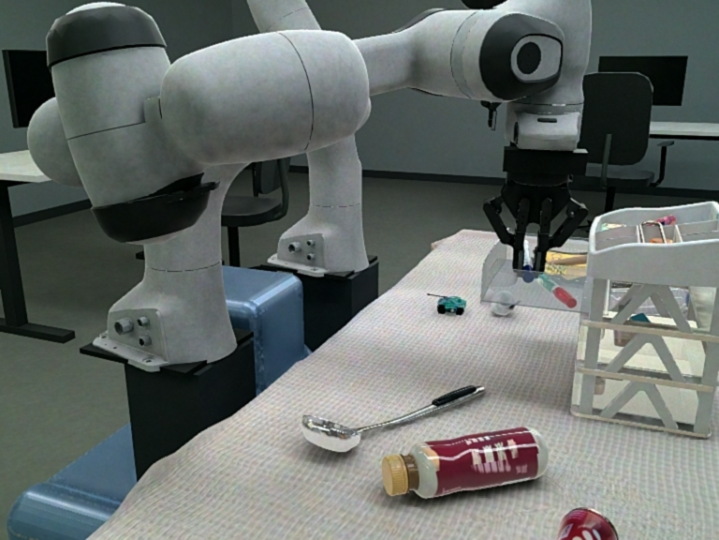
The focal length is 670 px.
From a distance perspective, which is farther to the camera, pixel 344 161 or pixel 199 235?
pixel 344 161

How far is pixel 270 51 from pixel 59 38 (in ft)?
0.591

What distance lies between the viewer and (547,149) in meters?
0.738

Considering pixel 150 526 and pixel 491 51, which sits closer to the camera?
pixel 150 526

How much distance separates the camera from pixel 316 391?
2.961 ft

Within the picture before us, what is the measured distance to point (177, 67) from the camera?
55.1 centimetres

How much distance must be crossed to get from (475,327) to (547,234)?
318 millimetres

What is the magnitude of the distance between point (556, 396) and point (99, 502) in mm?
839

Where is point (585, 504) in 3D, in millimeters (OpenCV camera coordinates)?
(226, 234, 672)

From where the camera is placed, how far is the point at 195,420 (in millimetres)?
982

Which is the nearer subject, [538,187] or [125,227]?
[125,227]

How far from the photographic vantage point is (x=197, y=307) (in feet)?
3.189

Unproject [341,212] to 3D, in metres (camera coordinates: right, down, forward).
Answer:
(-0.038, -0.119, 1.388)

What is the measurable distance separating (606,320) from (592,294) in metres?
0.038

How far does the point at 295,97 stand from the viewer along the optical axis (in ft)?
1.855

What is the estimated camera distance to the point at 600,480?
0.713 metres

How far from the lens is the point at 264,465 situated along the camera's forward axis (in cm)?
73.7
